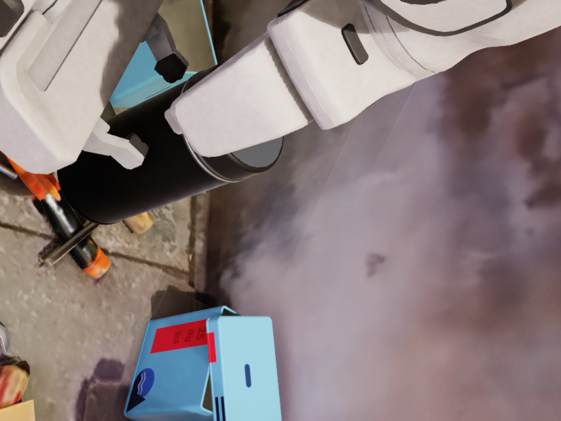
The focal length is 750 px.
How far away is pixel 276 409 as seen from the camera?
2.594 feet

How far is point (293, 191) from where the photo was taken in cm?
88.7

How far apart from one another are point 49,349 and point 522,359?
0.46 metres

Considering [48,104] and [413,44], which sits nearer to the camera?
[413,44]

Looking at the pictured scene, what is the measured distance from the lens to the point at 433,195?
0.75 metres

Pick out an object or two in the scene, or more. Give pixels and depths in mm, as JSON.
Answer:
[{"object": "light blue lid", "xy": [236, 384], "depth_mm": 754}]

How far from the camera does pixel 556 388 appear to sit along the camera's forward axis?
24.43 inches

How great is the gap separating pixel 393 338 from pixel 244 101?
40.7 centimetres

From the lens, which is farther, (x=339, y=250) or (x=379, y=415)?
(x=339, y=250)

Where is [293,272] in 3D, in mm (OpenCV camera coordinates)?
(15, 71, 856)

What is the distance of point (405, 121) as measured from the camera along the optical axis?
2.600 ft

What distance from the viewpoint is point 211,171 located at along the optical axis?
516 mm

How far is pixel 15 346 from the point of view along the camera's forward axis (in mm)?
736

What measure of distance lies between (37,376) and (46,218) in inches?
6.45

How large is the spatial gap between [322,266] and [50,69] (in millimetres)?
435

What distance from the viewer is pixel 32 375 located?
742mm

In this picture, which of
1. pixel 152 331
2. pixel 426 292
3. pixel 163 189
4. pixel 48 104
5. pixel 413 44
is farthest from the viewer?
pixel 152 331

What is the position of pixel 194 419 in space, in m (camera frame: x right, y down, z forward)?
(-0.089, 0.217, 0.776)
